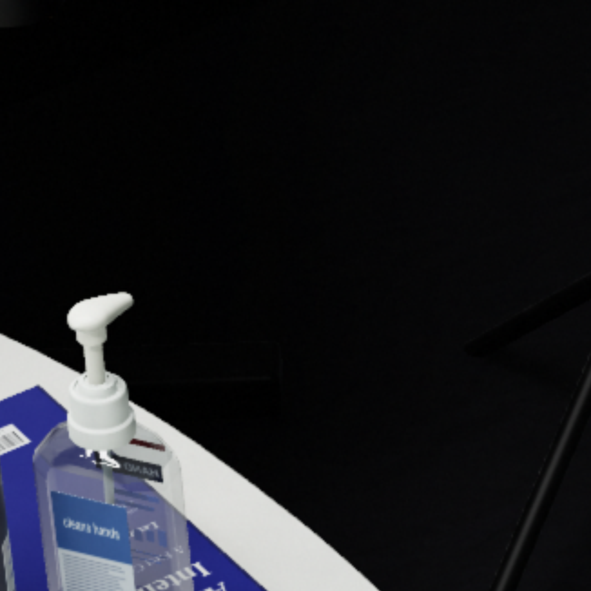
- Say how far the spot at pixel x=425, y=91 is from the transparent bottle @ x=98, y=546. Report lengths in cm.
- roughly 195 cm
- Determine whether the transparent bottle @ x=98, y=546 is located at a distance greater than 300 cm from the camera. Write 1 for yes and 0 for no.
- 0
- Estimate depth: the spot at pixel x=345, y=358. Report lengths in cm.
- The spot at pixel x=345, y=358 sits about 331 cm away.
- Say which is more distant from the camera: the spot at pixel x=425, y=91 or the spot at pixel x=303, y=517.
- That would be the spot at pixel x=425, y=91.
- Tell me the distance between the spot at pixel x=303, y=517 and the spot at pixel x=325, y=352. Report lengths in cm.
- Around 24 cm, point to point.
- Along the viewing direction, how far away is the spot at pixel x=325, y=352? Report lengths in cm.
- About 332 cm.
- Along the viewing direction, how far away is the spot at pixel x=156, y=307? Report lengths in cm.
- The spot at pixel x=156, y=307 sits about 339 cm away.
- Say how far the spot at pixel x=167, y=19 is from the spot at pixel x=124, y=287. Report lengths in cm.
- That's roughly 44 cm.
